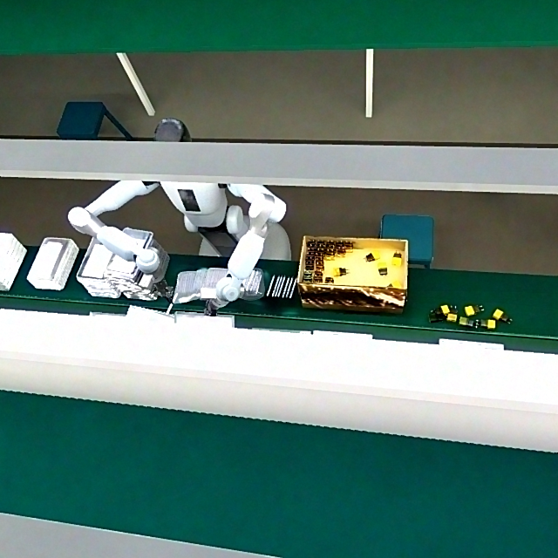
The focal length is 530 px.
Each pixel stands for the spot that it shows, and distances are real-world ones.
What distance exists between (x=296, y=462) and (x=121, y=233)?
3.975 ft

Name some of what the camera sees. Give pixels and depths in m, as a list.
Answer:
- stool (82, 113): 3.635 m
- brown box (369, 295): 2.303 m

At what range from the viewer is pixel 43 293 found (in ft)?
8.994

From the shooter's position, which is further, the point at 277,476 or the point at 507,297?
the point at 507,297

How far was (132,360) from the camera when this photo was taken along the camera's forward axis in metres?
1.948

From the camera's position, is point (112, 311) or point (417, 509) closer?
point (417, 509)

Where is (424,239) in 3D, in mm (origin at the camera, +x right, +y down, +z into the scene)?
(786, -215, 2892)

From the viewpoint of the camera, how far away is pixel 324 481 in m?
2.182

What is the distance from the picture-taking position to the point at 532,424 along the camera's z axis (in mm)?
1667

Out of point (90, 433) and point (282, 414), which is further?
point (90, 433)

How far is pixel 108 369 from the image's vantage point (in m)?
1.753

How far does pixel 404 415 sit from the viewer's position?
1.813 metres

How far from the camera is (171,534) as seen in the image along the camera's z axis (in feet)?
7.161

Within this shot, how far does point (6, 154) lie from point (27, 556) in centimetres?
118.7

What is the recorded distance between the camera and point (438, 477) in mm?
2129

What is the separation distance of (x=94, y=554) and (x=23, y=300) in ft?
6.122

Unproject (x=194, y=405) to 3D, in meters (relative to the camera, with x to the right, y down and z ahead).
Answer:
(-0.350, 0.528, 2.224)

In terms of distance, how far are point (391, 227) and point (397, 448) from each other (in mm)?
1242
